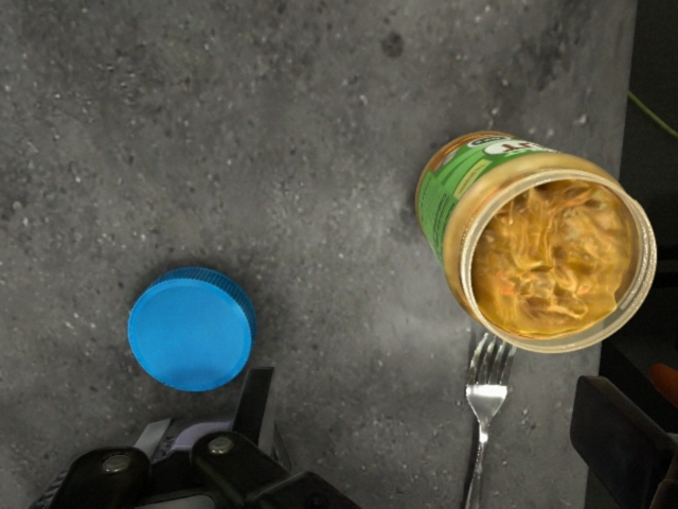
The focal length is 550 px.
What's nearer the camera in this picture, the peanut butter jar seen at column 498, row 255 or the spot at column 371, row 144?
The peanut butter jar seen at column 498, row 255 sits closer.
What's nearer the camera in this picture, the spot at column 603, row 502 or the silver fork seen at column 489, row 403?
The silver fork seen at column 489, row 403 sits closer.
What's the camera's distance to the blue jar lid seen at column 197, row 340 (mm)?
Roughly 319 mm from the viewpoint.
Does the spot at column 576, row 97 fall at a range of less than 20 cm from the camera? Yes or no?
no
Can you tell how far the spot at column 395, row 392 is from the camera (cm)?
The depth is 34.7 cm.
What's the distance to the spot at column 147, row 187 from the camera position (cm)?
Somewhere near 30.9 cm.
